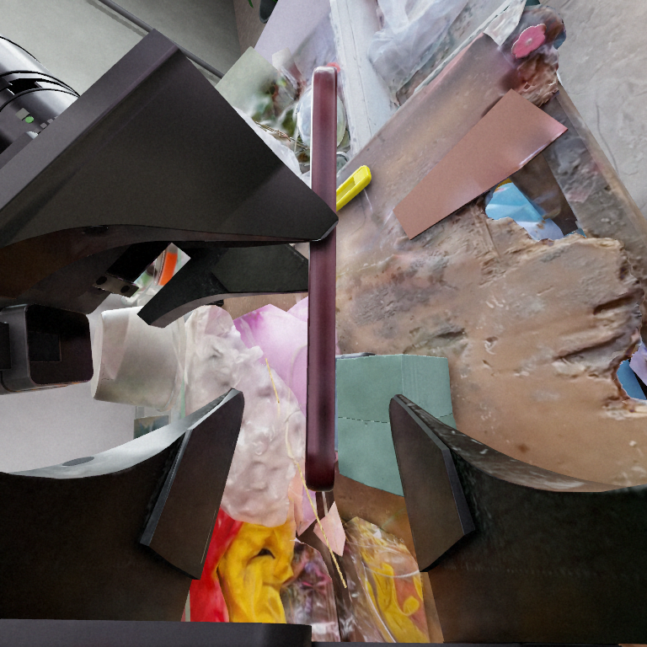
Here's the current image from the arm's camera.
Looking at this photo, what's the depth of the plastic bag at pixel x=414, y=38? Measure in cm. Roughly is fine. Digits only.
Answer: 78
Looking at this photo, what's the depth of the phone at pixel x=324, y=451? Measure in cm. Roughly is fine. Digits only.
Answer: 11
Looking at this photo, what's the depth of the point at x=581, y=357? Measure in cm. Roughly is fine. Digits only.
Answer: 22
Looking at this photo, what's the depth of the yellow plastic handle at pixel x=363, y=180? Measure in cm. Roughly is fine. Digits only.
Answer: 38
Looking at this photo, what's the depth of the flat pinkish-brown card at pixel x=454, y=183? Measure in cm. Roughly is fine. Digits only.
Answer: 30
